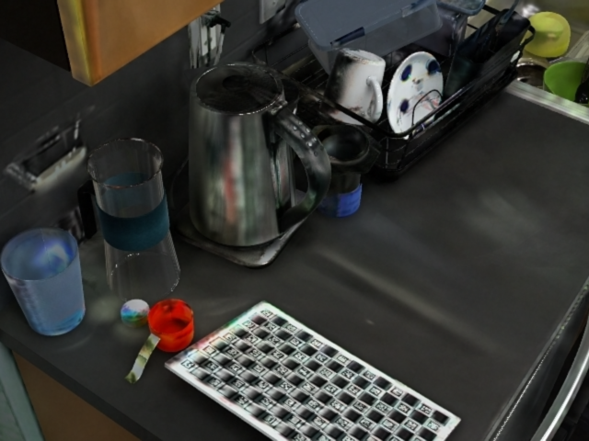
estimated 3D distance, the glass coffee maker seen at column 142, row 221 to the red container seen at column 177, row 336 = 149 mm
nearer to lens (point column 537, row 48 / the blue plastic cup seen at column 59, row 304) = The blue plastic cup seen at column 59, row 304
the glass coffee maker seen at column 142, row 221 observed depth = 1012 mm
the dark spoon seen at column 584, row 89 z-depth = 1569 mm
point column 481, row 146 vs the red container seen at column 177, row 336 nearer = The red container seen at column 177, row 336
